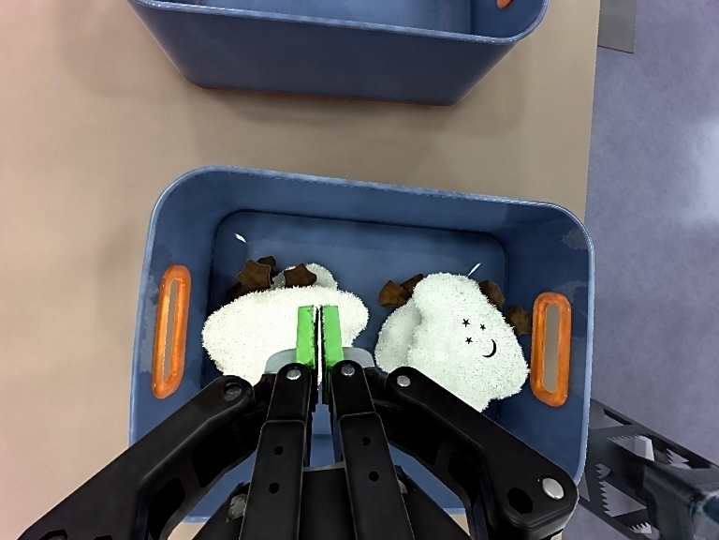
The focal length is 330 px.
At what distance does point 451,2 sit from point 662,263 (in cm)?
161.7

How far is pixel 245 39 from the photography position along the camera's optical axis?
0.216 meters

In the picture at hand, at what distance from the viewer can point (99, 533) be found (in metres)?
0.070

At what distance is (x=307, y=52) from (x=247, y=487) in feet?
0.822

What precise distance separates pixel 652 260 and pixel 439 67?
1.626 metres

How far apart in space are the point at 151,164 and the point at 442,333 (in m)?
0.264

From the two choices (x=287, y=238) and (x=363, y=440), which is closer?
(x=363, y=440)

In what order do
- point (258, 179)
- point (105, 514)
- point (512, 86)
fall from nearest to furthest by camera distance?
point (105, 514) → point (258, 179) → point (512, 86)

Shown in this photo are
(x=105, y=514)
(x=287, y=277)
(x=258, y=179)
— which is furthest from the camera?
(x=287, y=277)

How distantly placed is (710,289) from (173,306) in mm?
2008

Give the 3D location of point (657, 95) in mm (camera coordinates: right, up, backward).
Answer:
(1265, 741, -1410)

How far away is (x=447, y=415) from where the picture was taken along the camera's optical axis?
0.330 feet

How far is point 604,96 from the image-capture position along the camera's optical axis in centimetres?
137.2

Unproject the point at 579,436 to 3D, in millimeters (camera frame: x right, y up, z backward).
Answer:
(145, -110, -219)

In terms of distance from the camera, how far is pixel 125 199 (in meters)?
0.268

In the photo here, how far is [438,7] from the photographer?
30.0 cm

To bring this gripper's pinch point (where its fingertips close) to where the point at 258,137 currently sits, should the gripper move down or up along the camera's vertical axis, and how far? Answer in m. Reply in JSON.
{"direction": "up", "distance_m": 0.140}

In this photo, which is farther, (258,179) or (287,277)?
(287,277)

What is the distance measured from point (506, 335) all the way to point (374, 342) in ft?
0.339

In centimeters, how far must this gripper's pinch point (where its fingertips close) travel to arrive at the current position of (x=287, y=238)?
13.4

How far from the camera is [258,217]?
0.274 meters

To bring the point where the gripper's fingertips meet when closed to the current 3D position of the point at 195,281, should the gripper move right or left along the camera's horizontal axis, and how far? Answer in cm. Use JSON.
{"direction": "left", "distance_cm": 10.0}

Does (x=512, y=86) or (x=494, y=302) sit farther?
(x=512, y=86)

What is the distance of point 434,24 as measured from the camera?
29.9 centimetres

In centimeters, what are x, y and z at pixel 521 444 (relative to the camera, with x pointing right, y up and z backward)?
(4.6, -4.9, -9.3)

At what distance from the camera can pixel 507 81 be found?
0.319m

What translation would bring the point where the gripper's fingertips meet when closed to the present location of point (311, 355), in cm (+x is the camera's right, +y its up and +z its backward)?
(0.1, -0.6, 3.5)
